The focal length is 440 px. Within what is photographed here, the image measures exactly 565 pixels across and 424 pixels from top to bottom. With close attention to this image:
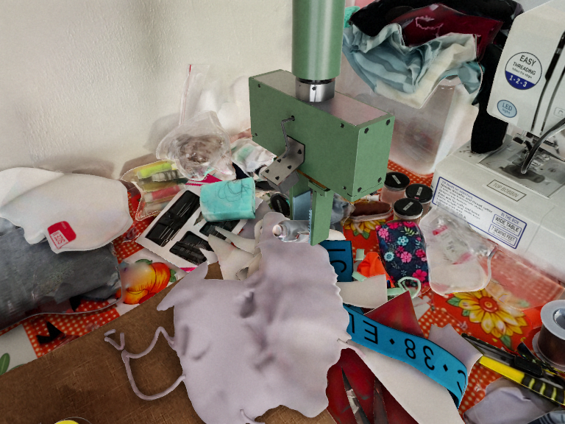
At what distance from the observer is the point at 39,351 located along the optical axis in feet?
1.770

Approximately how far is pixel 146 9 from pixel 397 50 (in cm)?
36.7

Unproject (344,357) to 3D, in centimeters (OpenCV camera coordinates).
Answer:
(7.3, 17.2, 52.4)

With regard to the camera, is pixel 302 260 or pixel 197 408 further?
pixel 302 260

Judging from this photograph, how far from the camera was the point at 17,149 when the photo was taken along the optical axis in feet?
2.002

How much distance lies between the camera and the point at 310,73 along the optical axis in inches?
14.76

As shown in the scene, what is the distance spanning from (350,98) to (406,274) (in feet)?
0.986

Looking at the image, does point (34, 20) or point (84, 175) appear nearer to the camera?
point (34, 20)

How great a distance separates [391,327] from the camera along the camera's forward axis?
508 millimetres

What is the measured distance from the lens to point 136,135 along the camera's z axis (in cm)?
72.3

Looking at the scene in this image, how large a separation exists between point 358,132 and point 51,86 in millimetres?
459

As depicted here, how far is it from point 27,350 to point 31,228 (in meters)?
0.161

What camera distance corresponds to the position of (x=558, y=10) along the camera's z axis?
1.723 ft

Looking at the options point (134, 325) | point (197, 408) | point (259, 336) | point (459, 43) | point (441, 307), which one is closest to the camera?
point (197, 408)

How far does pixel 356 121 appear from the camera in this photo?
359mm

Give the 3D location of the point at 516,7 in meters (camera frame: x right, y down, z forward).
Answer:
(0.331, -0.289, 0.629)

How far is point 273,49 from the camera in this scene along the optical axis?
82.3cm
